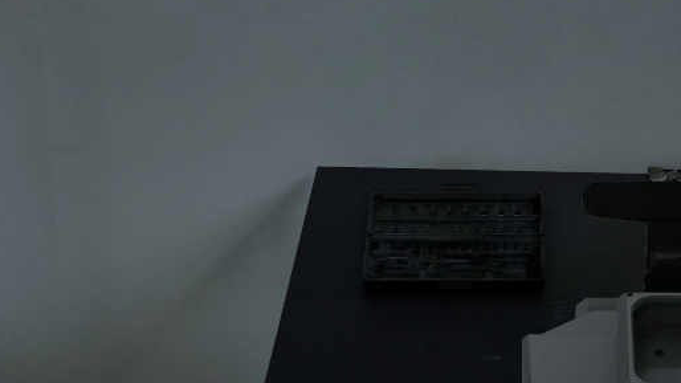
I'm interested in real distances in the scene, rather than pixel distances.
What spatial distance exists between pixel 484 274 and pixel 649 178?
14.10 inches

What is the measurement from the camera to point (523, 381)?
7.185 ft

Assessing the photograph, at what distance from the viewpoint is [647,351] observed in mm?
2176

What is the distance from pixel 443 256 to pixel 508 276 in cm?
9.6

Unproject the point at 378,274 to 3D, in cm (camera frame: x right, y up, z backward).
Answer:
(4.7, -10.5, -347.3)

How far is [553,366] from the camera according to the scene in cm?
217.8

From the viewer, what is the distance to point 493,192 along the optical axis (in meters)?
3.64

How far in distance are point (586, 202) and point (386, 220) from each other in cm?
124.2

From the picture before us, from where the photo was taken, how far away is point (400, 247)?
3.54 metres

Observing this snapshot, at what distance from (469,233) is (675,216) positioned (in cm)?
118.4

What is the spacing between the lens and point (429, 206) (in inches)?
143.37

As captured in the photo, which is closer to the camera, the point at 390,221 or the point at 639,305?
the point at 639,305

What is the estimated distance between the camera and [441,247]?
353.3 centimetres

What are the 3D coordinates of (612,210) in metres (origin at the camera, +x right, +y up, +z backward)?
(0.233, -0.016, -2.369)

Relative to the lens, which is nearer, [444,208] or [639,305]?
[639,305]

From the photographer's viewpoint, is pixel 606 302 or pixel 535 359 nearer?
pixel 535 359

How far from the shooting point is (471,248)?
3.52 metres
